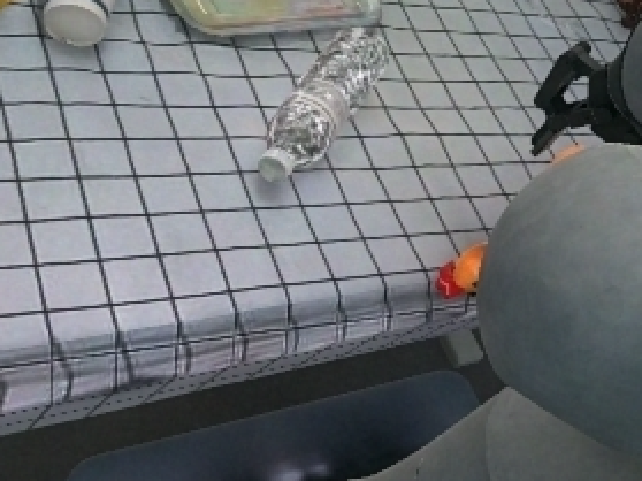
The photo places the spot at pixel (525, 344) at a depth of 29.7 centimetres.
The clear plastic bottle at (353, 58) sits 80.7 centimetres from the camera.
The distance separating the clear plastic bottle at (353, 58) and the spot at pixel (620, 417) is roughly 56.5 centimetres.
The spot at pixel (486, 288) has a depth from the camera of 31.8 centimetres.
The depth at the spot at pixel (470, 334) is 176.9 centimetres.
